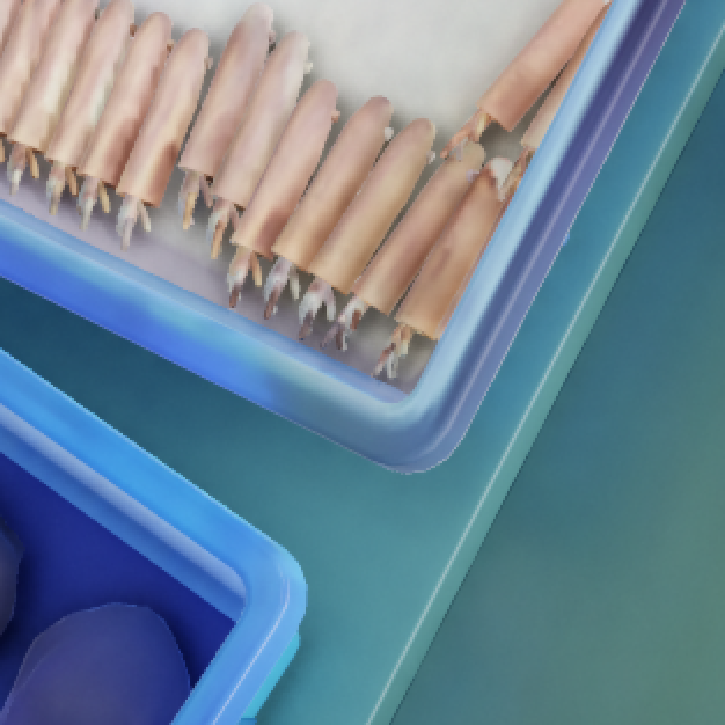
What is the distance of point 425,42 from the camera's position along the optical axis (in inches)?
39.66

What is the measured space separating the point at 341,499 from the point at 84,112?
6.86 inches

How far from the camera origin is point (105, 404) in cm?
104.5

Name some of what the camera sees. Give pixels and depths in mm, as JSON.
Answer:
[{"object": "large blue tray", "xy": [441, 397], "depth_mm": 904}]

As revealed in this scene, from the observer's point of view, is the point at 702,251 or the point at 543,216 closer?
the point at 543,216

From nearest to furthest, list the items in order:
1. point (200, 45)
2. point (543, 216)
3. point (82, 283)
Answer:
1. point (543, 216)
2. point (82, 283)
3. point (200, 45)

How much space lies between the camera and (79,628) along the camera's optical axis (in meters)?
0.998

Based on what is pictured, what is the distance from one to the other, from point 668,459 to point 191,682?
18.7cm

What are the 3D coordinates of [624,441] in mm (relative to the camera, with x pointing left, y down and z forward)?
(-91, 27, 982)

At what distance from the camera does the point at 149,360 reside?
104.2 cm

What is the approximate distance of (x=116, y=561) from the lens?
3.359 feet

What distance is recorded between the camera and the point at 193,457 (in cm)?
102.6

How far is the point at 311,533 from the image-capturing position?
1001 millimetres

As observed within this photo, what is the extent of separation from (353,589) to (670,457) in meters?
0.120

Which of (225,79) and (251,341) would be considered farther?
(225,79)

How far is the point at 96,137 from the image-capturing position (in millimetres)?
1033

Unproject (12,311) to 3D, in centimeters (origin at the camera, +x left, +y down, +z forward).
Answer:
(13.3, -1.9, 106.9)

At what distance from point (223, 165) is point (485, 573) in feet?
0.568
